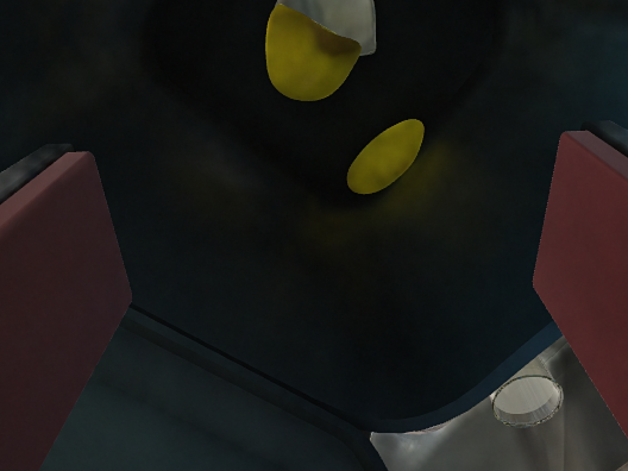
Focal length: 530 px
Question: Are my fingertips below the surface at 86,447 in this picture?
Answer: nope

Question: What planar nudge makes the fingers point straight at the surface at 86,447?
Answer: left 6.0 cm and down 7.3 cm

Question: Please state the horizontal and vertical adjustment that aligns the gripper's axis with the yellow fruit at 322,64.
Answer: left 0.1 cm and down 1.3 cm

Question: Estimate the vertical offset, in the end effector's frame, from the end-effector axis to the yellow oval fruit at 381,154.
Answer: down 6.3 cm

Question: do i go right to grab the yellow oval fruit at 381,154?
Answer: yep

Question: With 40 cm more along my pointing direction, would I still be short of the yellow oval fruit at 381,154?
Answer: nope

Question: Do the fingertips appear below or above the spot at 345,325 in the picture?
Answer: above

